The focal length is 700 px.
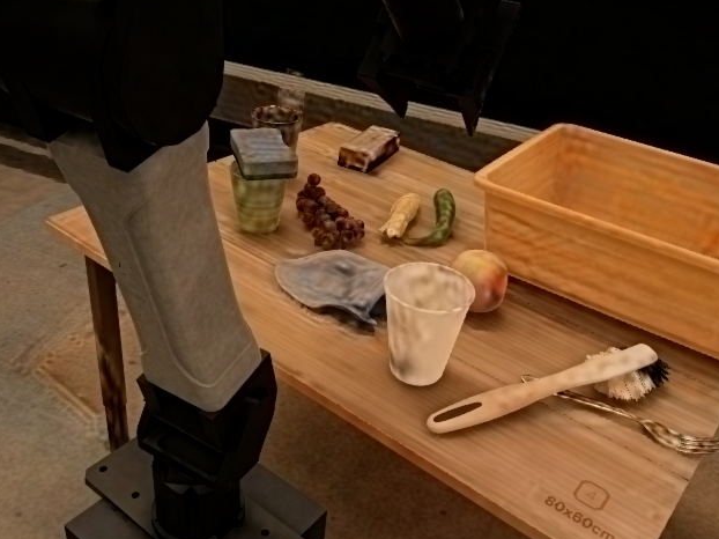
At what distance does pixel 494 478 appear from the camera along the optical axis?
1.977 feet

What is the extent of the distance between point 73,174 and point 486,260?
0.52 m

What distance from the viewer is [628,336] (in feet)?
2.64

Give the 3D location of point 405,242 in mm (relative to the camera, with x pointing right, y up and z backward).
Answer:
(61, 36, -933)

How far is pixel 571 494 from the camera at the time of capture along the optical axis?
59.5cm

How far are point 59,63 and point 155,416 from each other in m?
0.29

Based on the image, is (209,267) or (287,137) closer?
(209,267)

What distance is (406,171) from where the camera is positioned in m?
1.15

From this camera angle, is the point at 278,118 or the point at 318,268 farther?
the point at 278,118

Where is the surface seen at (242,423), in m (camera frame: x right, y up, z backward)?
(-0.078, -0.103, -0.471)

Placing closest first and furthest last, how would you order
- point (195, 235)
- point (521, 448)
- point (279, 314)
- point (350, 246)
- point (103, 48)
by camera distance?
point (103, 48) → point (195, 235) → point (521, 448) → point (279, 314) → point (350, 246)

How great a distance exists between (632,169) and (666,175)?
0.149ft

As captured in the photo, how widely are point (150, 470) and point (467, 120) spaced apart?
1.338 feet

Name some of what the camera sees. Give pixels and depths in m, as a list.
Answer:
- white dish brush (632, 376): 0.701 m
- blue grey cloth (312, 279): 0.835 m
- white container (431, 305): 0.716 m
- dark red grapes (321, 207): 0.937 m
- metal utensil (656, 430): 0.662 m
- light green cup (266, 202): 0.897 m

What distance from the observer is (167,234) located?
0.36 metres

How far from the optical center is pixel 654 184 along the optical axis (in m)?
0.99

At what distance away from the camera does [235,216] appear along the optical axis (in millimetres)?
962

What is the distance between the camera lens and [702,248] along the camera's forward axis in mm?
976
